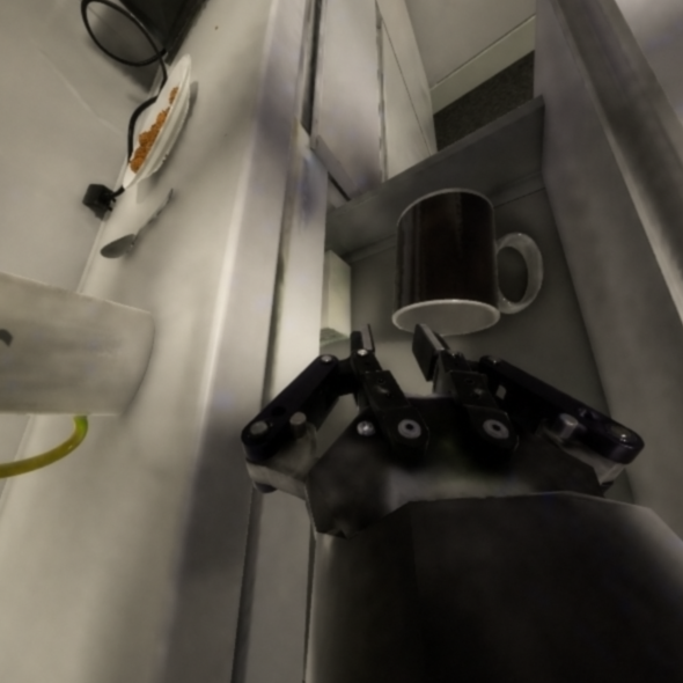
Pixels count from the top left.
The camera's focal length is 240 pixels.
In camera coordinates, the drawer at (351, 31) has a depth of 38 cm.
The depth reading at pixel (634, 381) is 12 cm.
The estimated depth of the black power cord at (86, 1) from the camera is 45 cm.
